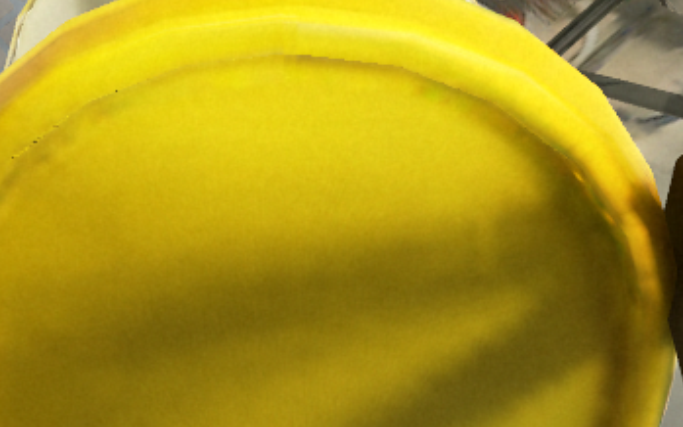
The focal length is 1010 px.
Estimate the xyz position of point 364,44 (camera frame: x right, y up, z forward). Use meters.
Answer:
(0.002, 0.015, 0.091)

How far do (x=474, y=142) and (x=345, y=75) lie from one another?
0.015m

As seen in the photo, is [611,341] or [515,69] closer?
[515,69]

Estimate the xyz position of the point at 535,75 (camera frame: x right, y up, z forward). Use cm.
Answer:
(1.8, 1.3, 9.4)

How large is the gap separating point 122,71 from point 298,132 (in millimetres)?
18

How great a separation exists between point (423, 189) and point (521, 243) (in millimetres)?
13

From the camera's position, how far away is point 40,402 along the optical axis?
11.9cm

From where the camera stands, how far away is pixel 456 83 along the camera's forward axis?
0.306 feet

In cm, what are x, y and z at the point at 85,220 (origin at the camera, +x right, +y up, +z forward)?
(-2.7, -0.1, 10.4)

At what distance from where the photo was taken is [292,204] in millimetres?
104

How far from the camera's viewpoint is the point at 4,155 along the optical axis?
96mm

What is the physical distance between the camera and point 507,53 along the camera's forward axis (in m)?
0.094

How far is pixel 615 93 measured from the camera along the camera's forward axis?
1.503ft

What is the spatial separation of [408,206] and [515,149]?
1.2 centimetres

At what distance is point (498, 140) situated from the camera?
0.100 metres

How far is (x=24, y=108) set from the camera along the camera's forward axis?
0.305 ft

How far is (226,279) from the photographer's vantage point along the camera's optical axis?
0.109m

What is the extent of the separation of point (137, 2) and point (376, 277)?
3.9 centimetres

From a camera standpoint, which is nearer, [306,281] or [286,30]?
[286,30]

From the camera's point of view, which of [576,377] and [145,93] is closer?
[145,93]
